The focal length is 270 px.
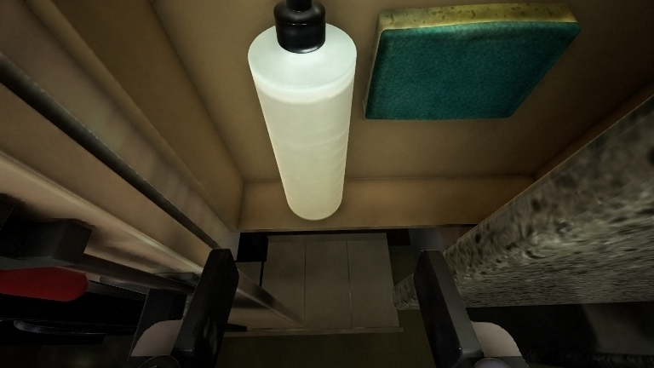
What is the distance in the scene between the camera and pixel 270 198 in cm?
32.1

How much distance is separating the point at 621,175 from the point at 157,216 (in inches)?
9.19

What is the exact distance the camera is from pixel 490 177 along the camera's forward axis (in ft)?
1.102

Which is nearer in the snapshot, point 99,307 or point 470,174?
point 99,307

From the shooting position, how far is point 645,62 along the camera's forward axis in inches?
7.89

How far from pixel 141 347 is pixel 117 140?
11.0cm

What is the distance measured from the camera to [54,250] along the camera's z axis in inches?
4.79

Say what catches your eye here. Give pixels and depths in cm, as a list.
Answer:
- green sponge (404, 69): 17.8 cm
- white soap bottle (311, 116): 15.6 cm

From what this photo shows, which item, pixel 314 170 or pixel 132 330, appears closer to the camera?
pixel 314 170

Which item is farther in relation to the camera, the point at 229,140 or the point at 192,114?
the point at 229,140

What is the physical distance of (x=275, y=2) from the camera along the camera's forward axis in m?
0.158

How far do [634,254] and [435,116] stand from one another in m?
0.149

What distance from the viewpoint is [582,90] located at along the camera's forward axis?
22.2cm

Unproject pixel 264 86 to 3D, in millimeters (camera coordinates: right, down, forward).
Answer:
(-34, -53, 146)

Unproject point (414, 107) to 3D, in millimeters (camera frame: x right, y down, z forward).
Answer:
(67, -58, 206)

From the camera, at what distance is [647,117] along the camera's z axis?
0.329ft

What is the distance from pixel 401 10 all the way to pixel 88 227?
214 millimetres

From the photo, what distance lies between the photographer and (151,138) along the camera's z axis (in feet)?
0.539
